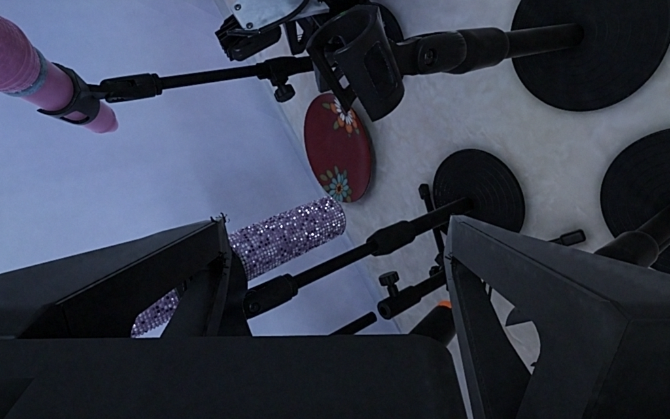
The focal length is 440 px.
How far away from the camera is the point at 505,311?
0.487 metres

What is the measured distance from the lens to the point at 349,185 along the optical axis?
2.122 feet

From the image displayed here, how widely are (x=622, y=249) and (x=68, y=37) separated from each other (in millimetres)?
805

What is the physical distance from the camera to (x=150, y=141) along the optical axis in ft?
2.234

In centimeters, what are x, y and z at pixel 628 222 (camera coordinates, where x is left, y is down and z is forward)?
(-23.1, 1.1, 34.3)

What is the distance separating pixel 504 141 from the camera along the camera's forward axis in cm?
42.3

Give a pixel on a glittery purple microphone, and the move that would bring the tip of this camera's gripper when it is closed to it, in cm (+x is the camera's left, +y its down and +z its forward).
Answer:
[258,246], offset (5.4, 1.7, 17.2)

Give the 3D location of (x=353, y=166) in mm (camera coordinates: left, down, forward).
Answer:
(-27, -62, 629)

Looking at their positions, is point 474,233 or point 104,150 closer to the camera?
point 474,233

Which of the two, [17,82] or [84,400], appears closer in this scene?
[84,400]

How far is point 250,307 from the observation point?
32.0 centimetres

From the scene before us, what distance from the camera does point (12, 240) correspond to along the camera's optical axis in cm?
55.3

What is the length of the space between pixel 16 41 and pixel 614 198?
1.399 ft

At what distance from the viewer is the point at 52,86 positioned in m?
0.305

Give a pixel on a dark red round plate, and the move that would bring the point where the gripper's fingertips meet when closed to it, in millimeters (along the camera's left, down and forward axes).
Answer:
(348, 178), offset (-19, -55, 516)

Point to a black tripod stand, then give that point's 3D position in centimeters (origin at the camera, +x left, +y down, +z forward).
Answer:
(407, 297), at (-6.7, 8.1, 40.2)

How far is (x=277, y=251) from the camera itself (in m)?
0.311

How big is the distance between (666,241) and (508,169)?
0.541 ft

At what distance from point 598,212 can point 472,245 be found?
33.1cm

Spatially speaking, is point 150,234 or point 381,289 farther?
point 381,289
